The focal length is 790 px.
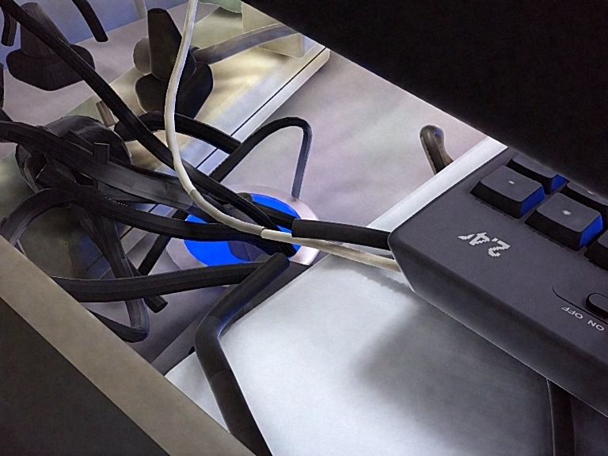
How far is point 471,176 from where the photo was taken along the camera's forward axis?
0.246m

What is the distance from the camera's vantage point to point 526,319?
19.7 cm

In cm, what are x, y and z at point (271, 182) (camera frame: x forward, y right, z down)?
(38.3, -1.6, -2.2)

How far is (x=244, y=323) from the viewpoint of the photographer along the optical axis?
23.5 cm

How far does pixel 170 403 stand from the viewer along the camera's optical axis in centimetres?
9.2

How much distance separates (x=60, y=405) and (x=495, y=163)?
0.197 meters

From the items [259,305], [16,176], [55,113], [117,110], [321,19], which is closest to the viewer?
[321,19]

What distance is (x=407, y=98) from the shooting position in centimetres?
44.9

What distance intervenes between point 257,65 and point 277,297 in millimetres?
192

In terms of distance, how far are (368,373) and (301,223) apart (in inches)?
2.18

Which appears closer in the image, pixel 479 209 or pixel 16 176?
pixel 479 209

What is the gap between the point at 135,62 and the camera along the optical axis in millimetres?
377

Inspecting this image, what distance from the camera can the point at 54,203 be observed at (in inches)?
10.84

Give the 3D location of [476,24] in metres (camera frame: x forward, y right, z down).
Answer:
(0.133, 0.029, -0.034)

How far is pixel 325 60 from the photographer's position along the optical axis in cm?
46.6

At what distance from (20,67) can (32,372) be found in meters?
0.318

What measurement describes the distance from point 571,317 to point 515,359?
3.5 cm

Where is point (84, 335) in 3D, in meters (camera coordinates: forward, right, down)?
(0.097, -0.027, 0.013)

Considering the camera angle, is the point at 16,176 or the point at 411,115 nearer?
the point at 16,176

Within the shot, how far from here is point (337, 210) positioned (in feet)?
1.214

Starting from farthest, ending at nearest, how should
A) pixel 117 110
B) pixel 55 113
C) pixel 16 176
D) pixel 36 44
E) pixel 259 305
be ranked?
pixel 55 113 > pixel 36 44 > pixel 16 176 > pixel 117 110 > pixel 259 305

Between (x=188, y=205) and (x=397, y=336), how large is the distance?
0.105m
